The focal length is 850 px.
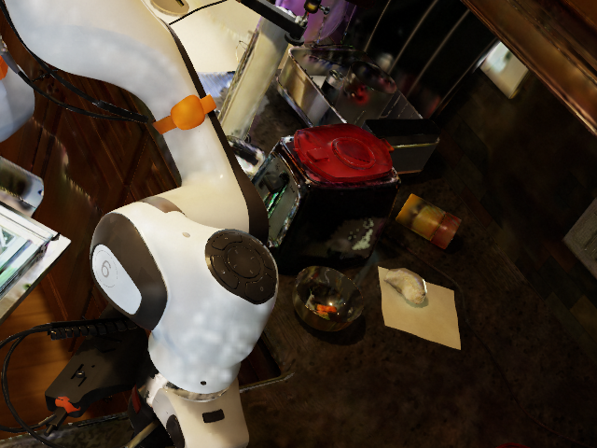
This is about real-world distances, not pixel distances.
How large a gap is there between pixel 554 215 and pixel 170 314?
1127 mm

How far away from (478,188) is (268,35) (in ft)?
1.935

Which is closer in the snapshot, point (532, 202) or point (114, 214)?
point (114, 214)

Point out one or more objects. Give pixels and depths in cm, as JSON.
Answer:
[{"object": "red lid", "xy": [355, 157], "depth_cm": 146.2}, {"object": "beige sheet", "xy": [425, 317], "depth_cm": 152.4}, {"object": "metal bowl", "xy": [351, 306], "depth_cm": 142.7}]

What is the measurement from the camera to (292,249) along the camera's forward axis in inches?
56.08

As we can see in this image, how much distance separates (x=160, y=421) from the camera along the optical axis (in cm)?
76.8

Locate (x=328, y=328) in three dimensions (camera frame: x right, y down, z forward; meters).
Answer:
(0.048, 0.166, 1.357)

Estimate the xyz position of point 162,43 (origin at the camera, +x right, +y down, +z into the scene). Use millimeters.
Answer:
(-124, -164, 774)

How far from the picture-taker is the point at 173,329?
0.720 meters

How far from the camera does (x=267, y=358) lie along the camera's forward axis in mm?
1407

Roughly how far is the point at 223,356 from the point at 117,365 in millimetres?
128

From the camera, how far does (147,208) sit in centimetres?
75.1

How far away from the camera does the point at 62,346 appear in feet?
7.564

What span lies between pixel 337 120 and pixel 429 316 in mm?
440

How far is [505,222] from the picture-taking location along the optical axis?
1.764 metres

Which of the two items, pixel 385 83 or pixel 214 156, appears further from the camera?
pixel 385 83

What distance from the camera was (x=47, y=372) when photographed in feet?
7.312

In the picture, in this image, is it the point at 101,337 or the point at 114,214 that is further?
the point at 101,337
